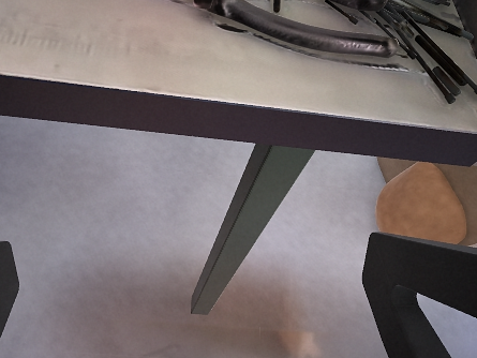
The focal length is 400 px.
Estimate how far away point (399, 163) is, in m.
1.057
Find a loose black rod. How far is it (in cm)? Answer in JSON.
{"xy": [450, 60], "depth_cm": 22.2}
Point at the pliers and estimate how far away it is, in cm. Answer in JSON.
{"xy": [355, 43], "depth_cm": 21.2}
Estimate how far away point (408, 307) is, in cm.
8.5
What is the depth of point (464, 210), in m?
0.866
